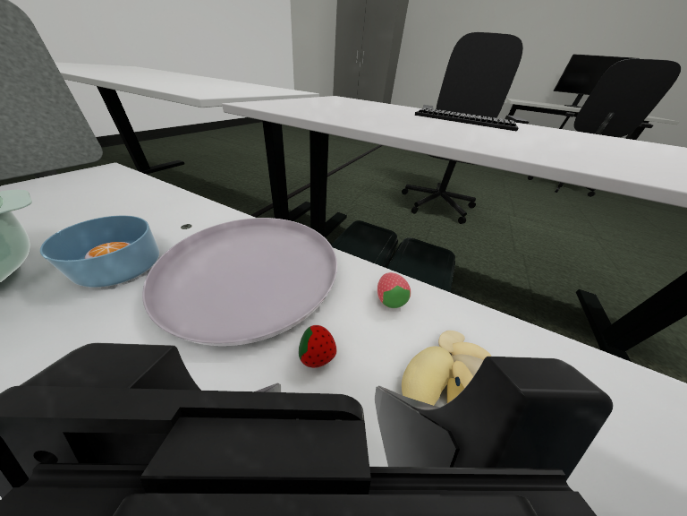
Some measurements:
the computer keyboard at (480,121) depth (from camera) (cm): 81.7
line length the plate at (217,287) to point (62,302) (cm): 18.7
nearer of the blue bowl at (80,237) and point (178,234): blue bowl at (80,237)
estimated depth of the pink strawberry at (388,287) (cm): 30.8
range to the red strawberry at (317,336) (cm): 24.1
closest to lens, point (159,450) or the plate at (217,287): point (159,450)
